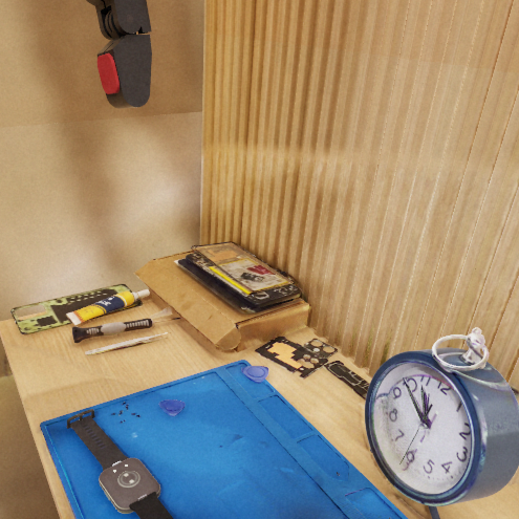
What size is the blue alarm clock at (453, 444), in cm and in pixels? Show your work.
True size ≈ 11.5 cm
Edges: (405, 351), (481, 498)
Size in the image = √((481 - 405)² + (498 - 351)²) = 165 px
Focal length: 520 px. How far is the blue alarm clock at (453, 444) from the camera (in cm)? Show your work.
Distance from the camera = focal length · true size / size in the image = 520 · 11.5 / 165 = 36.2 cm
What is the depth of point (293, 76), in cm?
57.0
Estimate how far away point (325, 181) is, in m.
0.570
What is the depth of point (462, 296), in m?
0.439
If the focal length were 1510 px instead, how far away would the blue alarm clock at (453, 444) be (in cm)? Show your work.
Distance from the camera = focal length · true size / size in the image = 1510 · 11.5 / 165 = 105.2 cm
